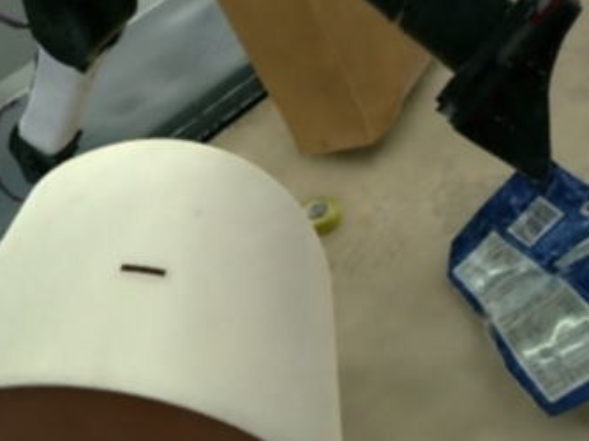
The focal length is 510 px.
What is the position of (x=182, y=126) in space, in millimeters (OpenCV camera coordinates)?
(-191, -156, 880)

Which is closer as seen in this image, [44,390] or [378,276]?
[44,390]

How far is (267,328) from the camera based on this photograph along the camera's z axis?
24.6 centimetres

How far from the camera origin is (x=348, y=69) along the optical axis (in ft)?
1.917

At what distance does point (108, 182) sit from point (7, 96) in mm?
1441

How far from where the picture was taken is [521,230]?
418mm

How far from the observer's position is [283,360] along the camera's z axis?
24.2cm

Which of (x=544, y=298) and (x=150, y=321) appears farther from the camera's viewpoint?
(x=544, y=298)

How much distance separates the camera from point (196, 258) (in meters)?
0.250

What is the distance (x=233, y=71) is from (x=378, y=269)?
581 millimetres

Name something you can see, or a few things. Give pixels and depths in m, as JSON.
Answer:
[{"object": "white round bin", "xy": [94, 392], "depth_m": 0.196}, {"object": "blue snack bag", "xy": [581, 291], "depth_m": 0.338}]

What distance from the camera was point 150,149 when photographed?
1.019ft

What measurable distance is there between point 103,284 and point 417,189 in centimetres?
41.8

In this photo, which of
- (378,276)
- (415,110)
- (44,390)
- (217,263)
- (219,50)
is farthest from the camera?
(219,50)

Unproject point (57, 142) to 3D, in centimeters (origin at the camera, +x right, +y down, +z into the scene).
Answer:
(-30.4, -9.8, 65.7)

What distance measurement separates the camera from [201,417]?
0.662 ft

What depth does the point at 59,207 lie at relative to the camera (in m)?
0.285

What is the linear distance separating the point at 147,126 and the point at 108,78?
1.058 ft
